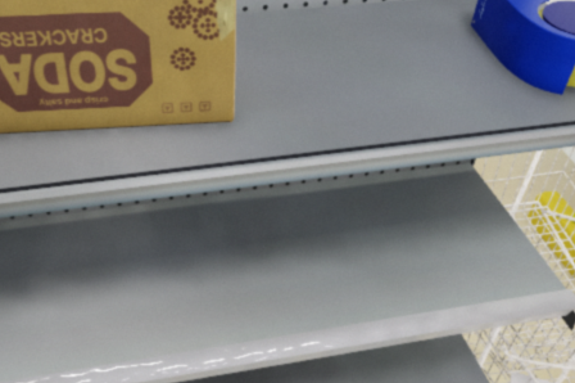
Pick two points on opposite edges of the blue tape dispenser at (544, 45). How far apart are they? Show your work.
Real size ≈ 9.4 cm
Edges: (532, 85), (558, 1)
Size in the image = √((558 − 532)² + (85 − 1)²) = 88 px
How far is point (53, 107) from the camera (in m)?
0.589
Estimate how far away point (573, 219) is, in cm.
100.2
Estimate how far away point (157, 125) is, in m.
0.615
